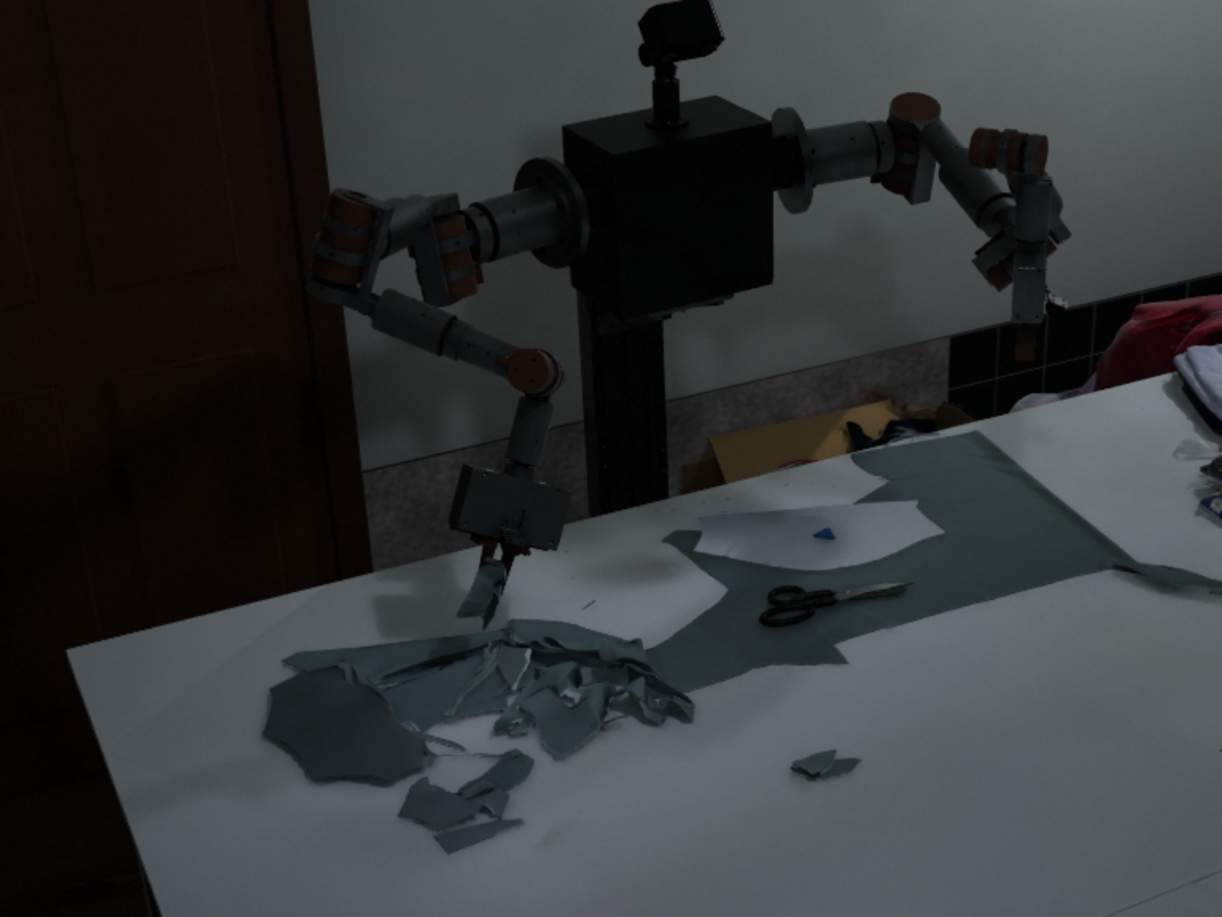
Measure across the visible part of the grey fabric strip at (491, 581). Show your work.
True span ≈ 8.1 cm
Edges: (474, 617), (501, 561)
Apparent span = √((501 − 474)² + (617 − 561)²) = 62 px
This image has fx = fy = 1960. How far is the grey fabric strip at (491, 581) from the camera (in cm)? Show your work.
Distance from the camera = focal length × true span / apparent span = 1960 × 8.1 / 62 = 256.1 cm
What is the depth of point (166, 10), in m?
3.386
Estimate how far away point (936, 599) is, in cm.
275.7
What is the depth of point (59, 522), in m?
3.689
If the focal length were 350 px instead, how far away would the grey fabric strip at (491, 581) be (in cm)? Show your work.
Distance from the camera = focal length × true span / apparent span = 350 × 8.1 / 62 = 45.7 cm
